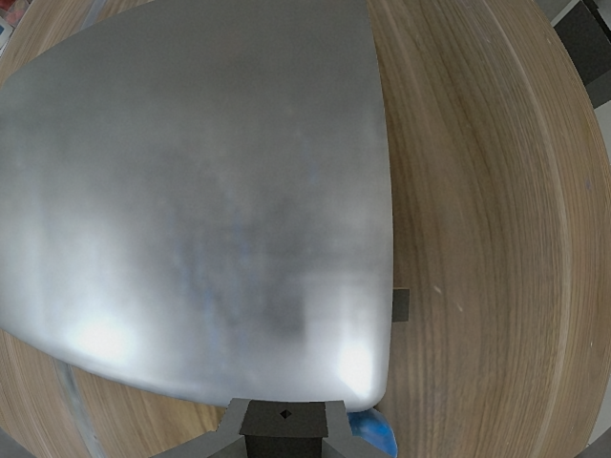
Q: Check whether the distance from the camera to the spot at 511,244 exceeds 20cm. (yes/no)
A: no
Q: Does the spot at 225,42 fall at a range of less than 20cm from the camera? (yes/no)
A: yes
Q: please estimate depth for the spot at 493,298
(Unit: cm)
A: Somewhere near 12.0cm.
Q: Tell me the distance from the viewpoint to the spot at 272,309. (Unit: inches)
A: 3.8in, roughly.
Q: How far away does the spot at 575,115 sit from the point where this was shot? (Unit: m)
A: I'd estimate 0.130m.
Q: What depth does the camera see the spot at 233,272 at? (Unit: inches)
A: I'd say 3.9in.
